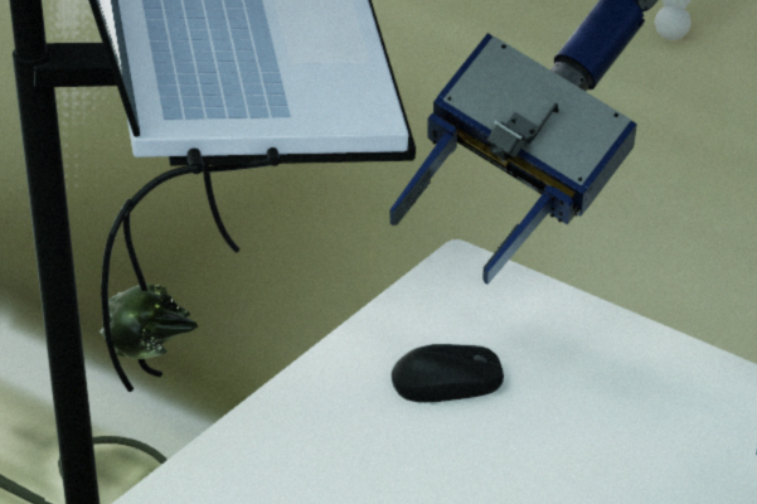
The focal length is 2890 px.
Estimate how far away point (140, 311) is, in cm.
247.3
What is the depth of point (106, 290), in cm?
243.5
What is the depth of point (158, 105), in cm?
248.6
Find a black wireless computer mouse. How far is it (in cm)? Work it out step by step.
Position in the image: (454, 381)
Edge pixels: (391, 377), (502, 367)
Apparent size = sqrt((502 - 391)^2 + (377 - 367)^2) = 111 px
True size: about 9.6 cm
Distance = focal length * true size / apparent size = 2890 * 9.6 / 111 = 249.9 cm
